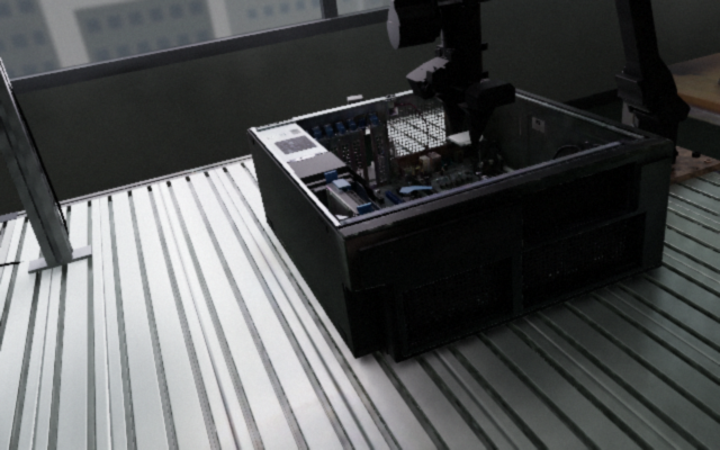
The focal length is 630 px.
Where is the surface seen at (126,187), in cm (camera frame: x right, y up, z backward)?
(-49.4, 8.0, -133.4)

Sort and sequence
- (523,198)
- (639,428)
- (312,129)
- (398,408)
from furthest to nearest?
(312,129) > (523,198) > (398,408) > (639,428)

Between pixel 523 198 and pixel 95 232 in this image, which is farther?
pixel 95 232

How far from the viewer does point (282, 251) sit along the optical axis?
0.99 meters

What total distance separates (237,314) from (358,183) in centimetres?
24.3

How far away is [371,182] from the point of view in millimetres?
1135

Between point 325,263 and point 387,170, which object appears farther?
point 387,170

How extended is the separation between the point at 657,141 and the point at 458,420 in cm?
40.3

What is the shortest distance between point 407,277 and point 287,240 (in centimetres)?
32.5

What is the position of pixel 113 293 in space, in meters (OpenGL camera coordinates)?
(-0.368, -0.101, -0.939)

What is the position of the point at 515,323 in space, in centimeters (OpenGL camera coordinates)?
(18.6, -11.7, -75.2)

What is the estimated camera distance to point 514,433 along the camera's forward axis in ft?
1.97

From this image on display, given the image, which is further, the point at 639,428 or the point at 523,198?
the point at 523,198

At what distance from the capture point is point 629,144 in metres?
0.74

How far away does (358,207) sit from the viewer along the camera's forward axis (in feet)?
2.25

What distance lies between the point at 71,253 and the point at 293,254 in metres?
0.40

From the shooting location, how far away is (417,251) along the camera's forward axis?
0.65 m

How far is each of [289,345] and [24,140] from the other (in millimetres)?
534

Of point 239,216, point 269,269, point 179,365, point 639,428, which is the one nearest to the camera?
point 639,428

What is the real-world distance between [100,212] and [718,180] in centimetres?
110.6

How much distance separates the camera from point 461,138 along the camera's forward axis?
0.97 meters

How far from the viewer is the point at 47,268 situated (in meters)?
1.03

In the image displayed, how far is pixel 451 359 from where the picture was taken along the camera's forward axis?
0.71 m
